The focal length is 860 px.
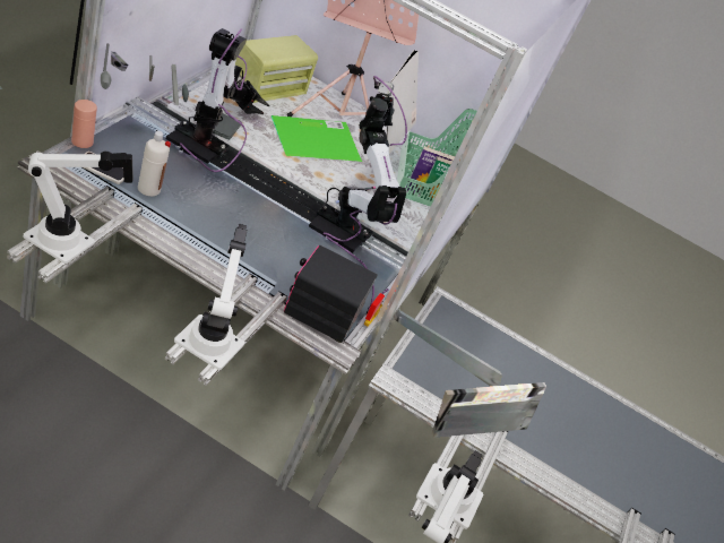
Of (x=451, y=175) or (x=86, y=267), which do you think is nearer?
(x=451, y=175)

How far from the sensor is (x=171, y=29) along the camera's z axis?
3136 mm

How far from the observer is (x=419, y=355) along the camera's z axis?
8.795ft

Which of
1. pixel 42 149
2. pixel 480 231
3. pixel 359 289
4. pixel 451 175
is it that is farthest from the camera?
pixel 480 231

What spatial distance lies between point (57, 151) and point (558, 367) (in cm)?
181.0

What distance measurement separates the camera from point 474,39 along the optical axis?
2137mm

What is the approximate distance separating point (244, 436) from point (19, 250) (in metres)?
1.15

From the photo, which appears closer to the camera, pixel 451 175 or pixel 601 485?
pixel 451 175

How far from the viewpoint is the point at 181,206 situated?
2816mm

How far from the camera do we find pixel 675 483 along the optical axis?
2.64 m

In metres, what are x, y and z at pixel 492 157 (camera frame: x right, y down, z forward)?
(0.462, -0.402, 3.032)

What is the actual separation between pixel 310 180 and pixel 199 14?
780 mm

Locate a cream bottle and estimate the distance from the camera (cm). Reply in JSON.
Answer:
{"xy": [149, 177], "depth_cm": 274.3}

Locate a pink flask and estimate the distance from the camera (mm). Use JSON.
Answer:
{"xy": [86, 129], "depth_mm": 2816}

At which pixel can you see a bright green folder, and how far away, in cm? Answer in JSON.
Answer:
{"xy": [292, 136], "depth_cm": 330.6}

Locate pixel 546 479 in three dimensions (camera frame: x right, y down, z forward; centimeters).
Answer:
(53.5, 60.1, 248.3)

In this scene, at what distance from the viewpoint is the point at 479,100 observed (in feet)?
11.21

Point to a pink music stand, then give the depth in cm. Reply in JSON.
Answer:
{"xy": [373, 13], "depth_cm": 314.8}

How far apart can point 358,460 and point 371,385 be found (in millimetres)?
812

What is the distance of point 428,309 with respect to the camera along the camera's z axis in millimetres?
2863

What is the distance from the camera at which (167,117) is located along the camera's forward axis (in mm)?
3162
